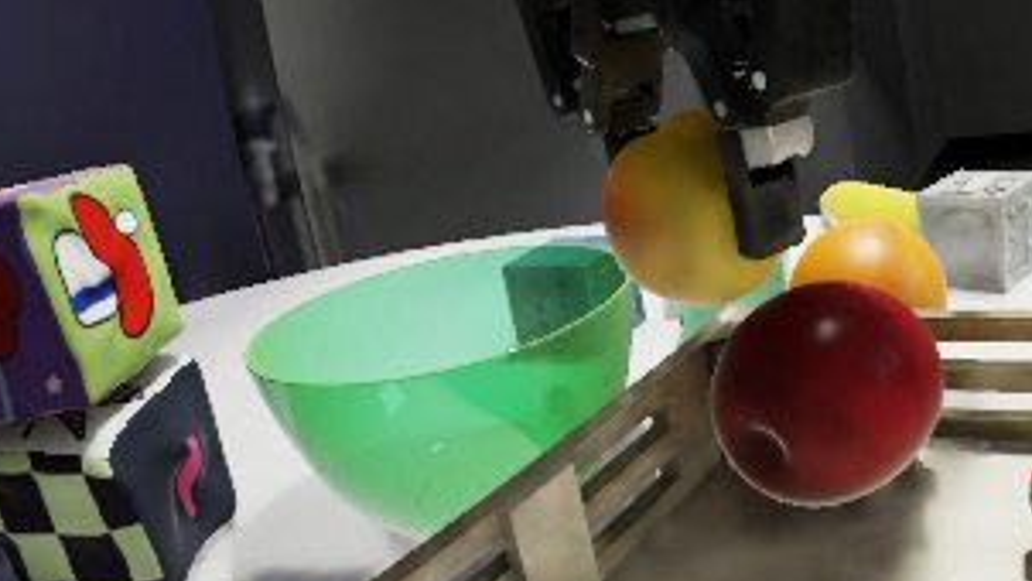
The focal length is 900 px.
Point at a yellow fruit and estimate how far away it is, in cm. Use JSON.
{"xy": [674, 210], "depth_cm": 25.1}
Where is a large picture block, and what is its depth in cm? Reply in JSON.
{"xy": [76, 309], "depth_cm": 27.2}
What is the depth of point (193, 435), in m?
0.319
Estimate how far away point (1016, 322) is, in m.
0.290
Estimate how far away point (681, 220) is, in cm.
25.0
